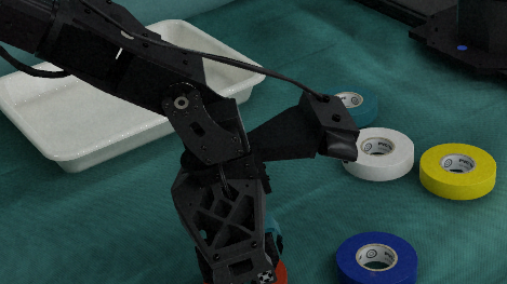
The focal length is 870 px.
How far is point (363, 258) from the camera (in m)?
0.800
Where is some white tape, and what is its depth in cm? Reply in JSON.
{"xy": [394, 148], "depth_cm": 93.2}
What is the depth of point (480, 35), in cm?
109.8
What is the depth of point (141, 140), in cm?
100.2
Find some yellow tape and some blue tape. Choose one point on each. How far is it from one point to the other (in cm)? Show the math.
Yellow tape: pixel (478, 185), depth ≈ 86.8 cm
Blue tape: pixel (386, 251), depth ≈ 79.4 cm
Gap in the image plane ≈ 11.7 cm
Depth gap = 86.8 - 79.4 = 7.4 cm
Straight-line distance = √(gap in the image plane² + depth gap²) = √(11.7² + 7.4²) = 13.8 cm
